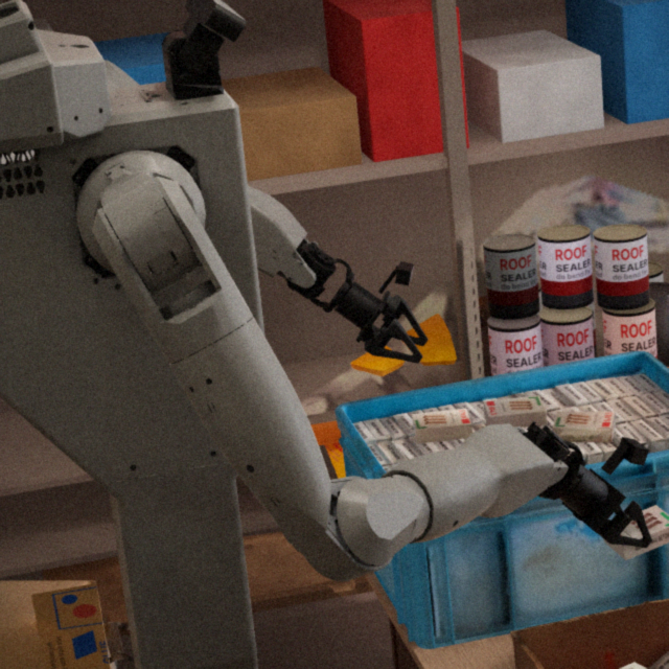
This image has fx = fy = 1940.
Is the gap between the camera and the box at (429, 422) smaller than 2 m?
no
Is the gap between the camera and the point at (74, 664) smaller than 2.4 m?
no
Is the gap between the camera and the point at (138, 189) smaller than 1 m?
no
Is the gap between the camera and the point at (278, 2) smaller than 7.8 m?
yes
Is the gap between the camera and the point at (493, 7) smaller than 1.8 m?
no
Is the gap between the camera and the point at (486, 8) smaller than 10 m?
yes
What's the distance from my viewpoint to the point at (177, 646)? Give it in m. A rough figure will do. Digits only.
2.6
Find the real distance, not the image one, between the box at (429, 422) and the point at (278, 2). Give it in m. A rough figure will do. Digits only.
1.3
